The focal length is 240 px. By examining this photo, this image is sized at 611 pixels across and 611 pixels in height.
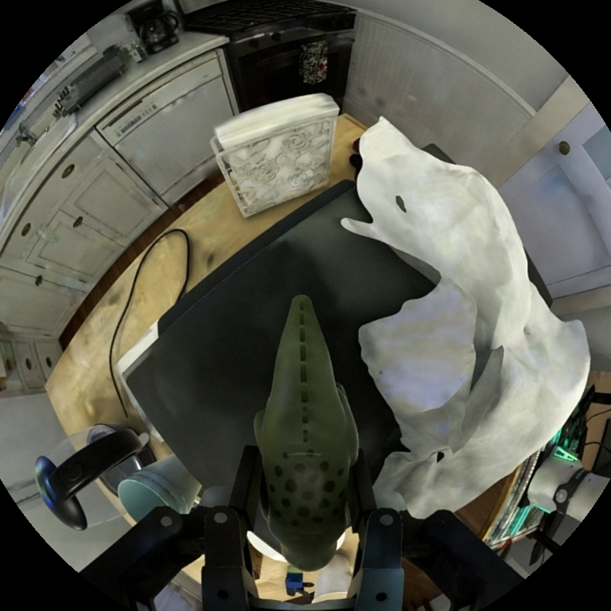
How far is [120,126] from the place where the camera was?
60.9 cm

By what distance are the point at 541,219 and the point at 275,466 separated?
1602mm

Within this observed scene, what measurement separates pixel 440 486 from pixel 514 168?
143.9 centimetres

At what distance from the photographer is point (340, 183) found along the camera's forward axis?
0.204m

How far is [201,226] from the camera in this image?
387mm

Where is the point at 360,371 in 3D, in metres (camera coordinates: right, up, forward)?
(0.036, -0.043, 0.149)

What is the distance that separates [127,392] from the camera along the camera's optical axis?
13.41 inches

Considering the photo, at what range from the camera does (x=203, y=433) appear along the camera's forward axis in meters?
0.143

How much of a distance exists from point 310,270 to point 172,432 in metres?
0.155

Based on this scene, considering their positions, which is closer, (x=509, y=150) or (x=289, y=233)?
(x=289, y=233)

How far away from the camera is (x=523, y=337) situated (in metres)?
0.127

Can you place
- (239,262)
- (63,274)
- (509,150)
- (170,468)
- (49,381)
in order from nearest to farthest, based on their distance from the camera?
(239,262) → (170,468) → (49,381) → (509,150) → (63,274)

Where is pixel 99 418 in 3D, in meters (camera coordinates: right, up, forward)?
(-0.424, -0.232, 0.332)

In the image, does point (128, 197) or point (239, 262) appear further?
point (128, 197)

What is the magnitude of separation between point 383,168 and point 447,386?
0.541ft

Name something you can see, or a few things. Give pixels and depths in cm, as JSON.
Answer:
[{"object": "green reptile toy", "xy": [303, 393], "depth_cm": 8.0}, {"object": "napkin holder", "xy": [236, 175], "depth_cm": 27.9}, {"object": "cupboard door", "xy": [44, 309], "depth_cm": 90.8}, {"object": "glass electric kettle", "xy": [96, 481], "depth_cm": 17.6}, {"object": "white towel", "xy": [479, 335], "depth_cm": 11.7}]

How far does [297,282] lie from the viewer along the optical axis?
15.8 cm

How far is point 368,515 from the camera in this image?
0.063m
